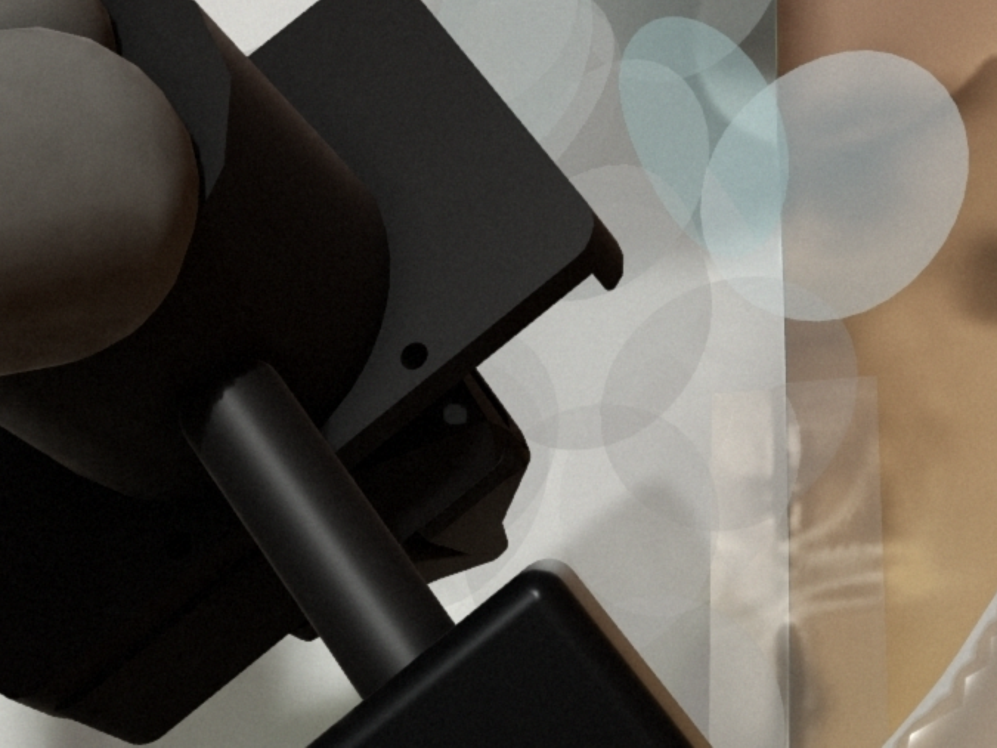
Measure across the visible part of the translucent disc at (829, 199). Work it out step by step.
True span ≈ 6.5 cm
Opposite edges: (751, 304), (926, 71)
Span in pixels = √((926 − 751)² + (304 − 71)²) = 291 px
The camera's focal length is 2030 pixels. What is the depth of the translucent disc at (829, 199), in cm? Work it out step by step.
Distance = focal length × true span ÷ span in pixels = 2030 × 6.5 ÷ 291 = 45.3 cm
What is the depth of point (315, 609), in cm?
23.9
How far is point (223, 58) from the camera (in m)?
0.247
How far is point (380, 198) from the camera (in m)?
0.286
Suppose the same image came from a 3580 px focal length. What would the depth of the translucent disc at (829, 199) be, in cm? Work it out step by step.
Distance = focal length × true span ÷ span in pixels = 3580 × 6.5 ÷ 291 = 80.0 cm
